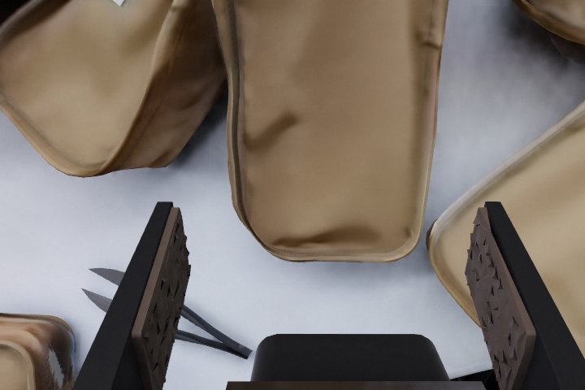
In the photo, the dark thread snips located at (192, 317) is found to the left of the gripper.
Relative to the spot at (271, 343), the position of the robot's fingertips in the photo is higher.
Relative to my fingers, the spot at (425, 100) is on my right.
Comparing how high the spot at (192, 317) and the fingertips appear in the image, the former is lower.
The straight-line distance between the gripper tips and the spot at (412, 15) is 4 inches.
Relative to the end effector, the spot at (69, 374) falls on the left.
